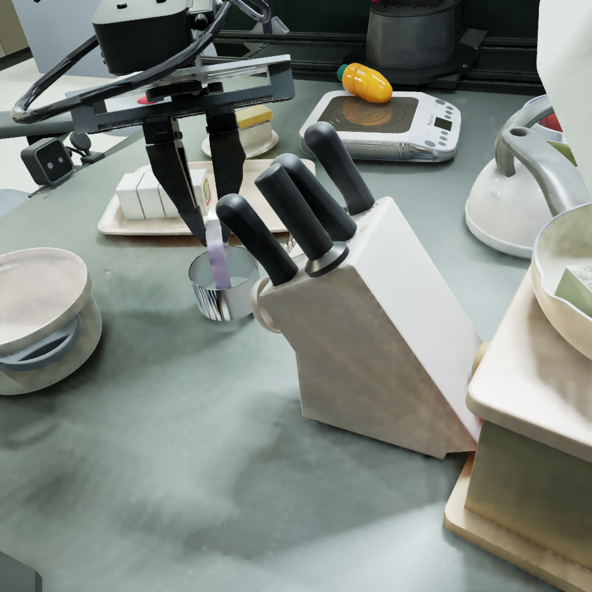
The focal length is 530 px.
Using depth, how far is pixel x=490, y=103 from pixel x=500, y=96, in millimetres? 25 mm
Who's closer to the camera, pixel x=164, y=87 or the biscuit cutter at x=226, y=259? Pixel x=164, y=87
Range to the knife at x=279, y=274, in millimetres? 278 mm
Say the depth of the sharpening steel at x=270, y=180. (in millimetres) 242 mm
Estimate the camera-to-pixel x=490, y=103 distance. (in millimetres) 730 mm
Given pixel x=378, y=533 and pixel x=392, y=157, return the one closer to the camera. Pixel x=378, y=533
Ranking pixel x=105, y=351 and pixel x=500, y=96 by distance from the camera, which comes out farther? Pixel x=500, y=96
